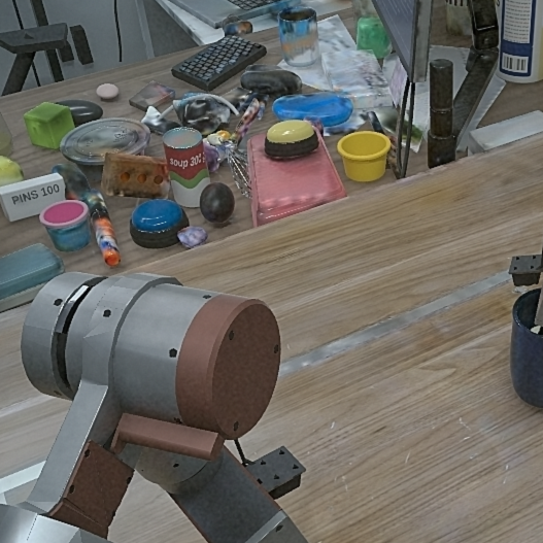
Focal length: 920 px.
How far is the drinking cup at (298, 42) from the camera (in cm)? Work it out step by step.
Real size ~ 11.6 cm
Endpoints: (296, 7), (301, 66)
Size in the image = sqrt((301 - 296)**2 + (66 - 7)**2) = 59 px
Depth = focal length * real size / size in the image = 920 * 11.6 / 59 = 180.9 cm
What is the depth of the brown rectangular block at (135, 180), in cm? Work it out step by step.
Real size ~ 6.4 cm
Endpoints: (134, 197), (138, 155)
Size in the image = sqrt((138 - 134)**2 + (197 - 155)**2) = 42 px
Depth = focal length * real size / size in the image = 920 * 6.4 / 42 = 140.2 cm
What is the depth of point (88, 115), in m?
1.609
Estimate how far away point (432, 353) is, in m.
1.017
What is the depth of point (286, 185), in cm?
135.0
